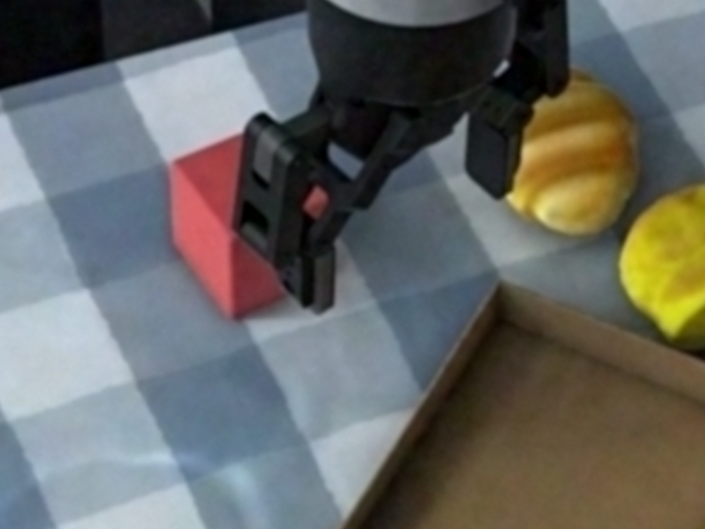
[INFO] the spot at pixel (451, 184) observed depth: 1.4 m
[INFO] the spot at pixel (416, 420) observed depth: 1.3 m
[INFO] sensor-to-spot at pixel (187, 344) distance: 1.4 m
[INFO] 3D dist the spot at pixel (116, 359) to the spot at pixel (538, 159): 0.2 m
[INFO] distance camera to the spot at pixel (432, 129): 1.2 m
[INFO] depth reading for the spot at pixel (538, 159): 1.4 m
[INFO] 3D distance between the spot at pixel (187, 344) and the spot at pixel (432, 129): 0.2 m
